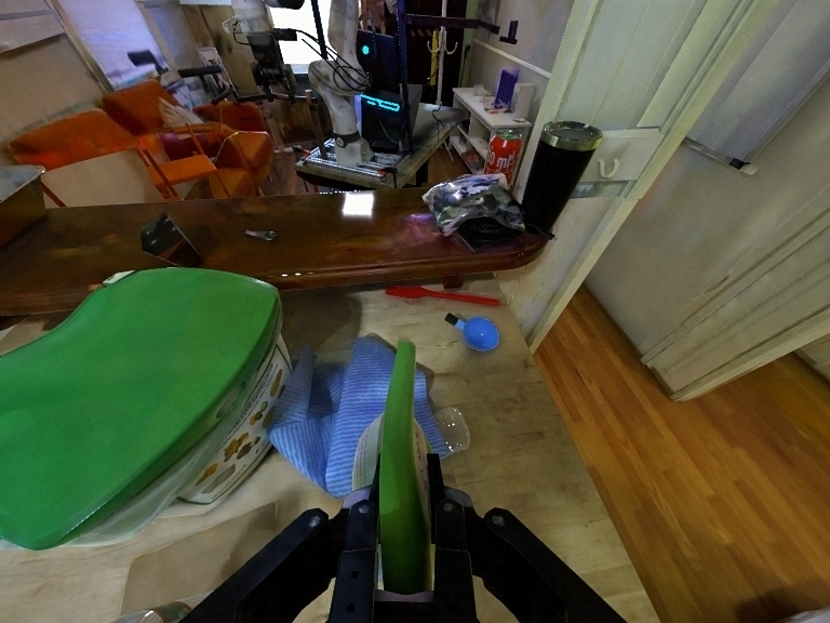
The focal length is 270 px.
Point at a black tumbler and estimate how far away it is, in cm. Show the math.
Location: (549, 163)
Opposite edges: (531, 162), (577, 185)
Size in the image = sqrt((577 - 531)^2 + (185 - 162)^2) = 51 px
Physical size ≈ 8.5 cm
Distance = focal length * physical size / size in the image = 270 * 8.5 / 51 = 45.0 cm
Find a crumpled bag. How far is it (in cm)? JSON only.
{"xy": [468, 206], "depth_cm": 47.1}
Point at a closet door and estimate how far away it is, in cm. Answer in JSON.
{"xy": [786, 291], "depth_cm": 97.7}
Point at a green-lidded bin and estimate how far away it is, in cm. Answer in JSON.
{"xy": [147, 332], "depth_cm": 28.3}
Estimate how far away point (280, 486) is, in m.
0.399
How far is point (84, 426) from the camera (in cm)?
23.1
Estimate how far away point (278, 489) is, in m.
0.397
